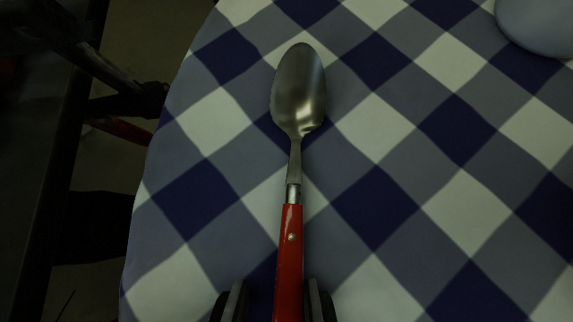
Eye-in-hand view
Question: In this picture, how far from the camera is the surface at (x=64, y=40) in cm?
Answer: 11.5 cm

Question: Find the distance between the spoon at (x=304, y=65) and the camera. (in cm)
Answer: 14.9 cm

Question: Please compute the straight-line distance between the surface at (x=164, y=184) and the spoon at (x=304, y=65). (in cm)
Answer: 12.9 cm

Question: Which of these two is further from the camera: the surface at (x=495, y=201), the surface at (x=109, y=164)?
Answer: the surface at (x=109, y=164)

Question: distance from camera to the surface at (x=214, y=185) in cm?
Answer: 14.6 cm

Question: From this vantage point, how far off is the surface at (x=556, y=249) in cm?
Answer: 13.3 cm

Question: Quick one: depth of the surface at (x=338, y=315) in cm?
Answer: 12.5 cm

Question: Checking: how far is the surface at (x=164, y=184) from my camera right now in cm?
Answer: 14.6 cm

